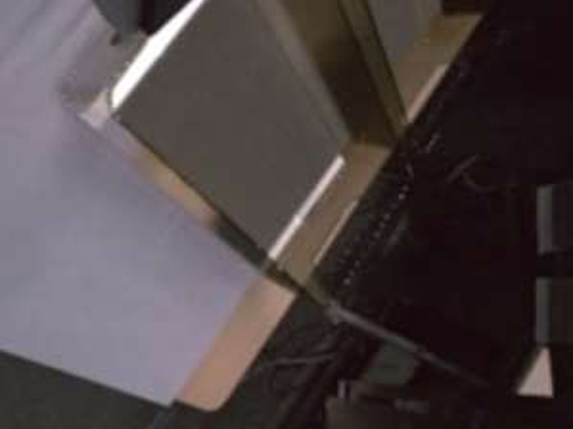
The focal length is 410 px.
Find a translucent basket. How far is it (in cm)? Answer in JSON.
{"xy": [259, 60], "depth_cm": 31.8}
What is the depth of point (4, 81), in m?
0.22
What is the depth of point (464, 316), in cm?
135.1
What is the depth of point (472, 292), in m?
1.52
